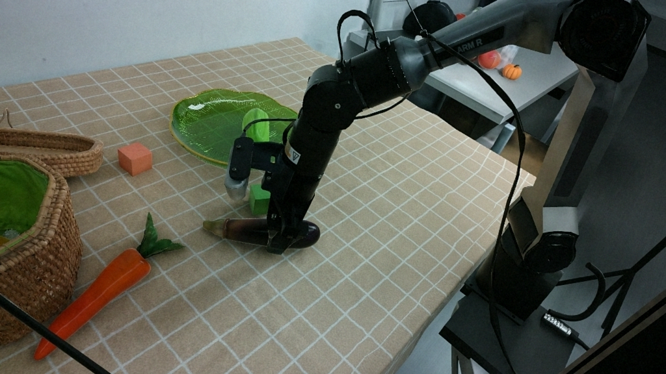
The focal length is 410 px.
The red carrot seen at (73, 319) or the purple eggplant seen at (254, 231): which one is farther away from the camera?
the purple eggplant
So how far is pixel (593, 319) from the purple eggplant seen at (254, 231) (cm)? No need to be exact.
about 167 centimetres
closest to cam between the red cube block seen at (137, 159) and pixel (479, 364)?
pixel (479, 364)
